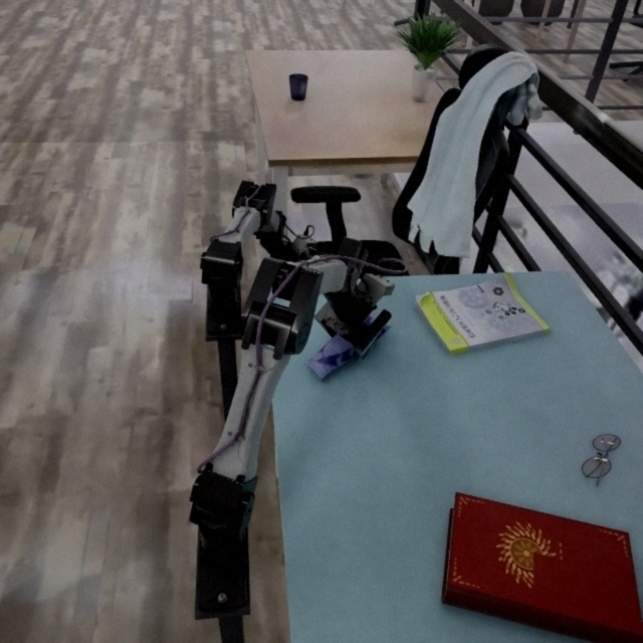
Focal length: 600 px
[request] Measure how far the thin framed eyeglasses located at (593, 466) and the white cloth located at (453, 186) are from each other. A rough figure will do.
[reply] About 0.9 m apart.
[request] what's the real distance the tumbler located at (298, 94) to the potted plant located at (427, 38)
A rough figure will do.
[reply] My estimate is 0.5 m.
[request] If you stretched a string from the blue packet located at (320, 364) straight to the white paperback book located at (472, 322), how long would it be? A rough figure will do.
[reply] They're about 0.4 m apart.
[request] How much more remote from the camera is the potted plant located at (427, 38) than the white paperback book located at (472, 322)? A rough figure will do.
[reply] by 0.8 m
